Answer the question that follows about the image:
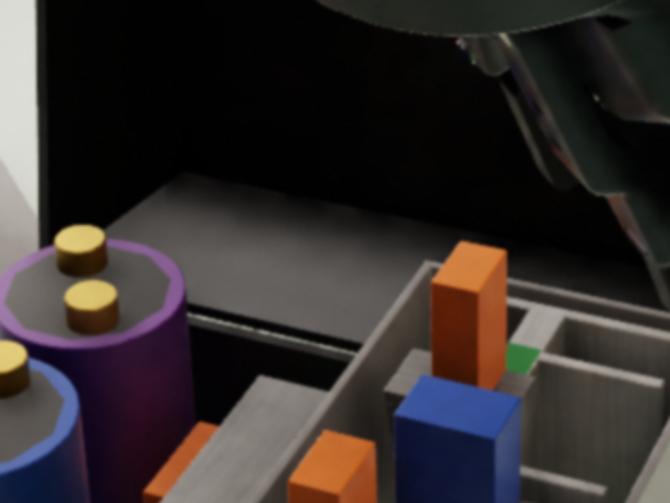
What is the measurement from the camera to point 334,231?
1.998 feet

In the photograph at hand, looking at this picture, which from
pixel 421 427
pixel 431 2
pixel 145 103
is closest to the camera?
pixel 431 2

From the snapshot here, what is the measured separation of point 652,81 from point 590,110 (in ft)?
0.108

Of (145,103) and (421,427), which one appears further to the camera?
(145,103)

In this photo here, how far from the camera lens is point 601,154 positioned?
1.054ft

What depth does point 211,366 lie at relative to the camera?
1.866ft

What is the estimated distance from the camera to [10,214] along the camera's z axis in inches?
26.79

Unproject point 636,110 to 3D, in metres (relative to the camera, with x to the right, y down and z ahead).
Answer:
(0.038, -0.018, 0.296)

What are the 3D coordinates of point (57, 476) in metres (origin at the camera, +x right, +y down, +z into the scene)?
(-0.058, 0.047, 0.493)

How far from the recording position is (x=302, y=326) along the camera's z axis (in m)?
0.558

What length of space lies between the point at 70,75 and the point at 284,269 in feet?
0.237

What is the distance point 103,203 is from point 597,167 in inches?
11.60

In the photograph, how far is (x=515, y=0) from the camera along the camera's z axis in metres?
0.263

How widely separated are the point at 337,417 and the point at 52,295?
0.298ft

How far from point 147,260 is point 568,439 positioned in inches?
4.45

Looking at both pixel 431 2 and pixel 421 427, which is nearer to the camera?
pixel 431 2

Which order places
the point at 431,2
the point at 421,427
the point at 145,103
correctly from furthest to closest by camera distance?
the point at 145,103 > the point at 421,427 > the point at 431,2

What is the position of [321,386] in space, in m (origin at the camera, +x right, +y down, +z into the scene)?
(-0.003, 0.032, 0.557)

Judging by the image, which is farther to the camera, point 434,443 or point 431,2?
point 434,443

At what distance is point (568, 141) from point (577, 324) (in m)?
0.186

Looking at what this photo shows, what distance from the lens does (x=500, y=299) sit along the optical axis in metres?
0.466

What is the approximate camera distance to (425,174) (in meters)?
0.611

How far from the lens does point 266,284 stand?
578 millimetres
